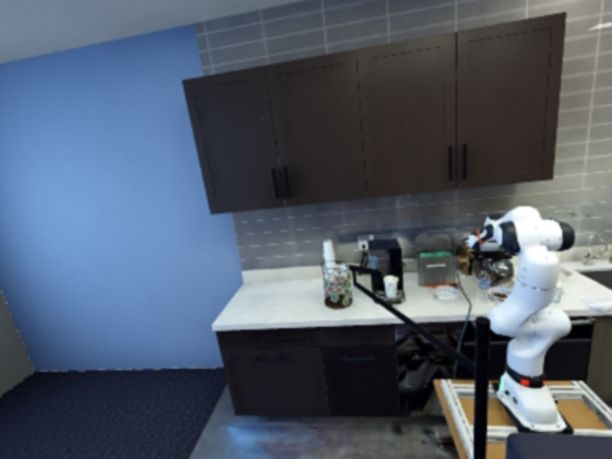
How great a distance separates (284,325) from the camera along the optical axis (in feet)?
5.72

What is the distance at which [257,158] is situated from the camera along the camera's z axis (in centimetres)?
177.5

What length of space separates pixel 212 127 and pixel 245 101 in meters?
0.27

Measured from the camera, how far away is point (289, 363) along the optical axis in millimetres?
1853

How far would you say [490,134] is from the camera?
61.61 inches

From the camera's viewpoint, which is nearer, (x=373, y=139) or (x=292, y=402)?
(x=373, y=139)

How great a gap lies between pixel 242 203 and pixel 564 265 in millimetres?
2272

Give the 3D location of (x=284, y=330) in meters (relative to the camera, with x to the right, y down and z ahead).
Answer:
(-0.136, 0.631, 1.780)

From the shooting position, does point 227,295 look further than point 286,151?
Yes

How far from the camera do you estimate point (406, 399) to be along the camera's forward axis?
5.912 ft

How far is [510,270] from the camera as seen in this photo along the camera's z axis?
1725 mm

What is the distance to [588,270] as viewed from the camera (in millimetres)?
1864

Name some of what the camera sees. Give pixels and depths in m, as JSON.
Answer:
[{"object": "bin", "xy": [436, 246], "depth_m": 1.949}]

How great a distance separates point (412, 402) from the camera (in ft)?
5.94

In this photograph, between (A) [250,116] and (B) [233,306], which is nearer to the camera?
(A) [250,116]

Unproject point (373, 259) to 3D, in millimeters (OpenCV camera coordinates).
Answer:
(407, 181, 1702)

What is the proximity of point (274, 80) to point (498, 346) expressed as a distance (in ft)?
6.59

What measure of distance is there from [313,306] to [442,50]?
167.1 centimetres
